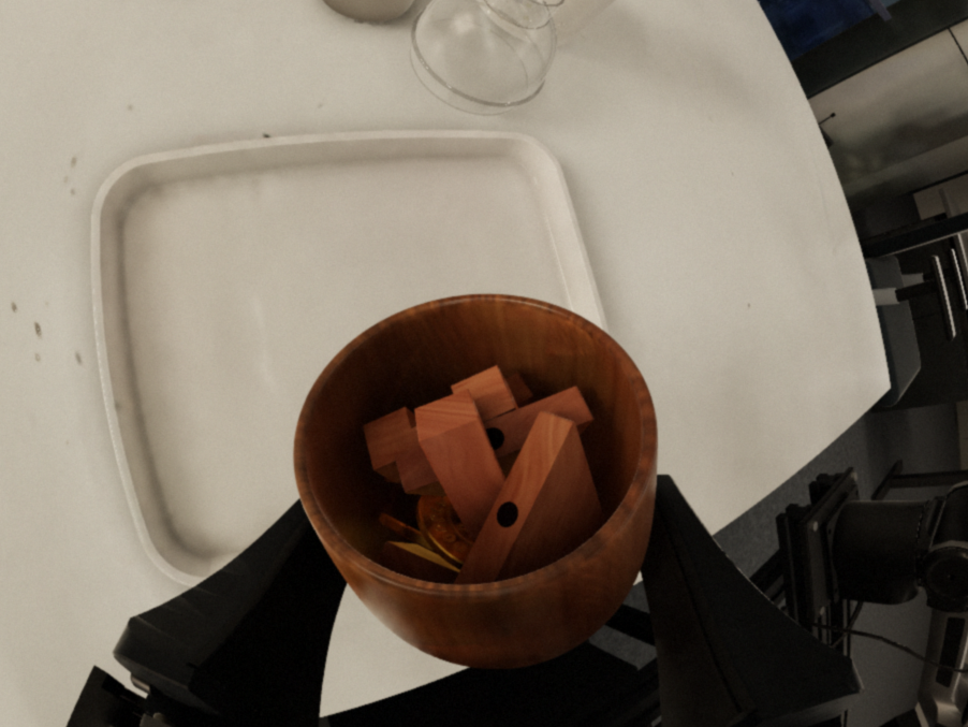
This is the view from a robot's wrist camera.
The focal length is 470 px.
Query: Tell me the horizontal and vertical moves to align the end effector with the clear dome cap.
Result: left by 0.019 m, up by 0.135 m
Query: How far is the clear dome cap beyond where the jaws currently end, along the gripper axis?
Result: 0.166 m
